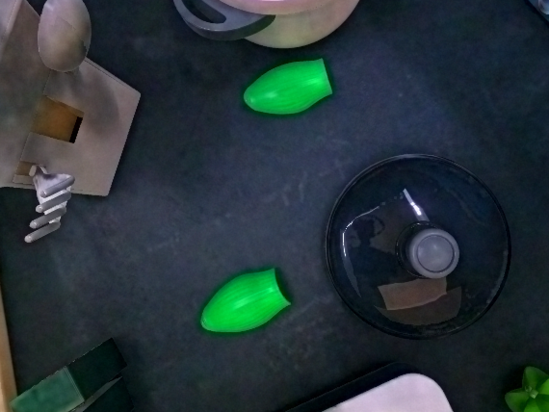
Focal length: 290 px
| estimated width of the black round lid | 0.113 m |
